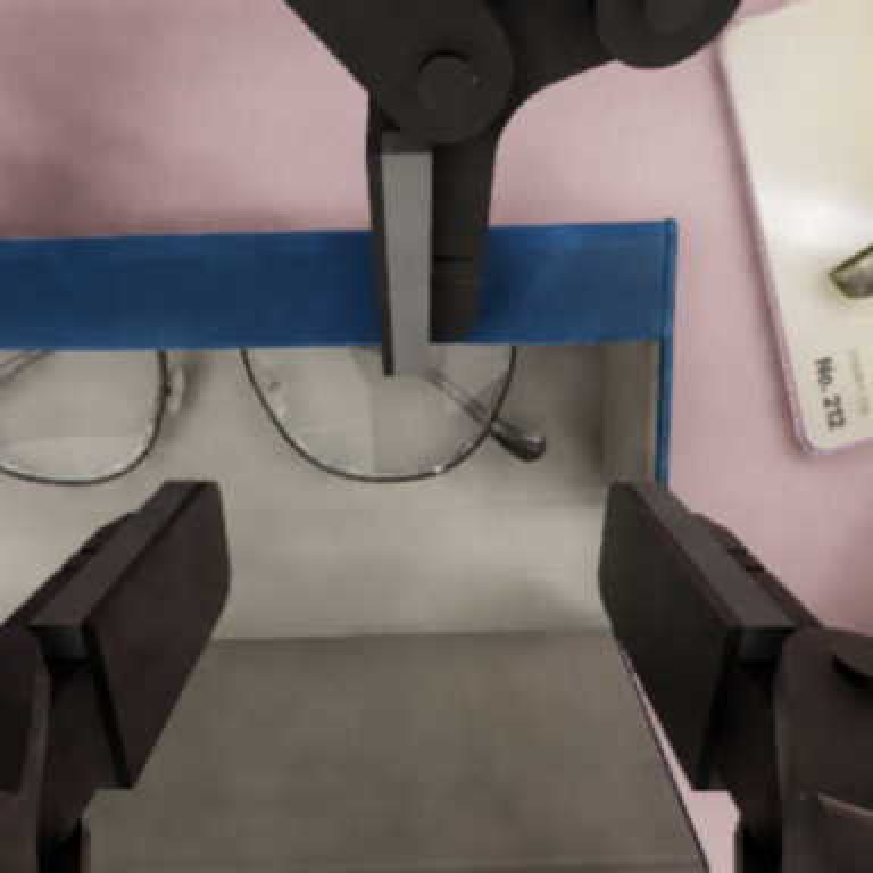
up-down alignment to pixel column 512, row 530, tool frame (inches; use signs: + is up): -0.8
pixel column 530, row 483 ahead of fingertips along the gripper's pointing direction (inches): 1.6
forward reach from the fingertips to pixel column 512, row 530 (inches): 1.5
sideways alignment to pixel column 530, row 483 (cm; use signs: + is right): 2.6
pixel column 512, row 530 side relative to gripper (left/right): right
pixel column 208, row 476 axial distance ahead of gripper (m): 0.040
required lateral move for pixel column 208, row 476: left
